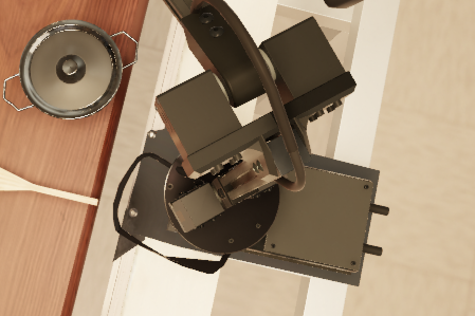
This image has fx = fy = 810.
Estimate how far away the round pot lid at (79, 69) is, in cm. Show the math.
True size ≈ 9.9 cm
Endpoints: (19, 69), (122, 69)
Size in pixels = 122 - 19 = 103 px
Distance from the camera = focal length · true size / size in pixels = 810 · 9.9 / 103 = 77.9 cm
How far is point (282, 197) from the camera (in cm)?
77.4
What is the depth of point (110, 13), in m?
0.84
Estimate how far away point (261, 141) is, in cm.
44.1
